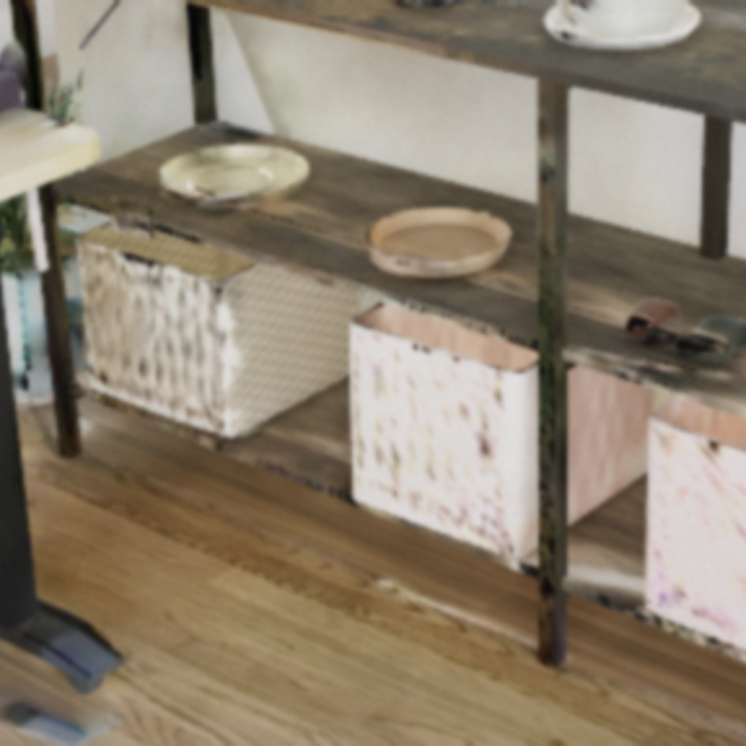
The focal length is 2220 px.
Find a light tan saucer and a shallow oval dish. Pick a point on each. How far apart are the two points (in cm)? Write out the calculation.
Light tan saucer: pixel (472, 231), depth: about 279.0 cm
Shallow oval dish: pixel (195, 180), depth: about 302.1 cm
Difference across the image: about 35.8 cm
Depth difference = 302.1 - 279.0 = 23.1 cm
Distance = sqrt(difference across the image^2 + depth difference^2) = sqrt(35.8^2 + 23.1^2) = 42.6 cm
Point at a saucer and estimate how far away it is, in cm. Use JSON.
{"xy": [672, 37], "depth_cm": 236.1}
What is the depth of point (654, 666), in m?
2.654
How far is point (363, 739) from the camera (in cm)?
256.1
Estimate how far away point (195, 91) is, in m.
3.240
